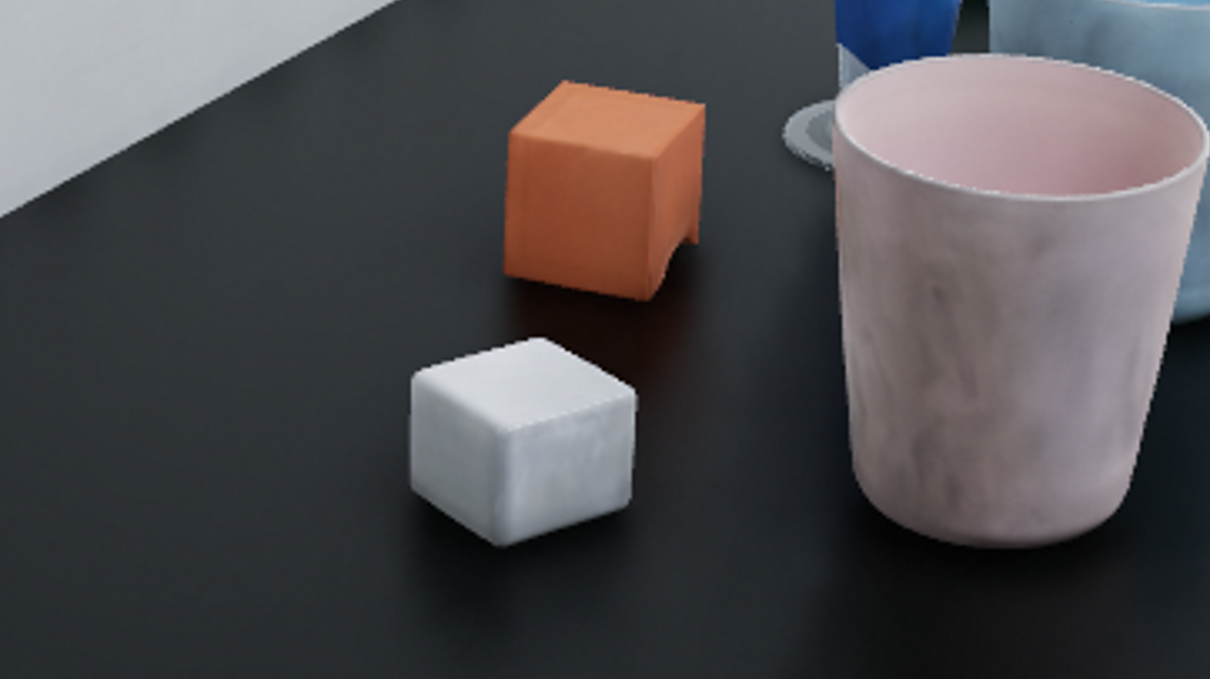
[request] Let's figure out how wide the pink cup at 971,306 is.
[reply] 0.066 metres.
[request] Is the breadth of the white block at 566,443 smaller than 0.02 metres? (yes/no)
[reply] No.
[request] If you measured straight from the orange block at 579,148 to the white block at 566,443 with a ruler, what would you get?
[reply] 0.120 metres.
